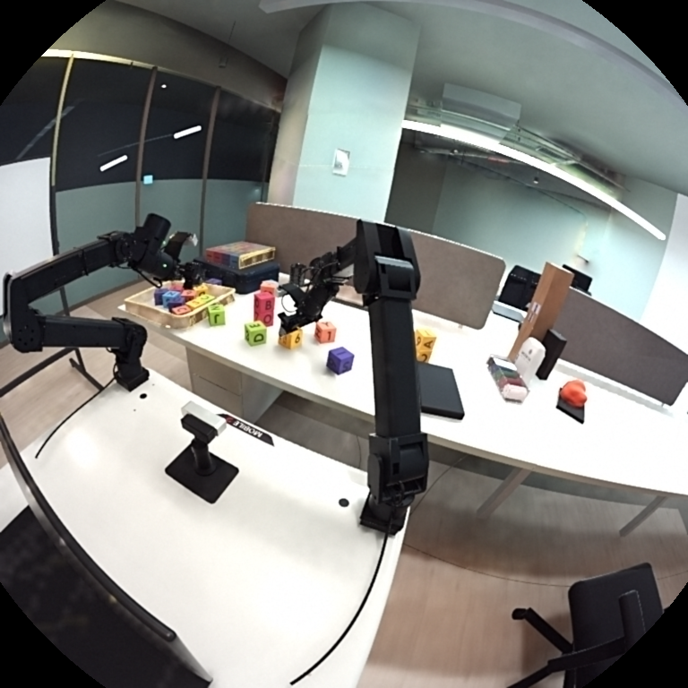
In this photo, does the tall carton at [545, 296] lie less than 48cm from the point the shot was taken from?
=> No
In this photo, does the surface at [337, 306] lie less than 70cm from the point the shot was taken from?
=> No
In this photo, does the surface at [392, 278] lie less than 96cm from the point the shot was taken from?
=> Yes
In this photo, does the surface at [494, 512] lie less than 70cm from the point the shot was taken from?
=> No
